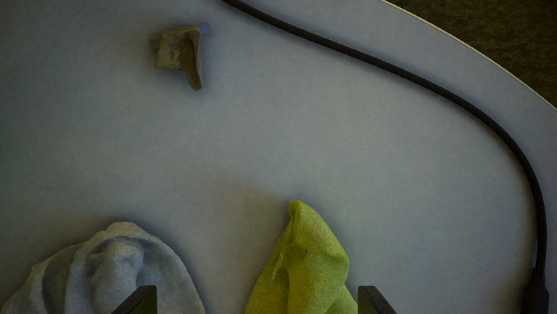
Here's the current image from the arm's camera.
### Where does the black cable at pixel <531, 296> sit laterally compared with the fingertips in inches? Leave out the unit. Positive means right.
+8.4

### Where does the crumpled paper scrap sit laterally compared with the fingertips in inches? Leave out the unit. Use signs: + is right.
-2.4

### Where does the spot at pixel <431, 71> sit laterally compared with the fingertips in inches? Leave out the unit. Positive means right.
+5.2

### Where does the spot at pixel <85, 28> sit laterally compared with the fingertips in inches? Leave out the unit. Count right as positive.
-5.4

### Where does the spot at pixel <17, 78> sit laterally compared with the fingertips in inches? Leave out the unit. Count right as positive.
-7.4

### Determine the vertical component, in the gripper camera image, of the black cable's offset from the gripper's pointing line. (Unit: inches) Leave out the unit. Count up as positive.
-2.2

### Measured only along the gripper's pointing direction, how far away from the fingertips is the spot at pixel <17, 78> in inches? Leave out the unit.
4.1

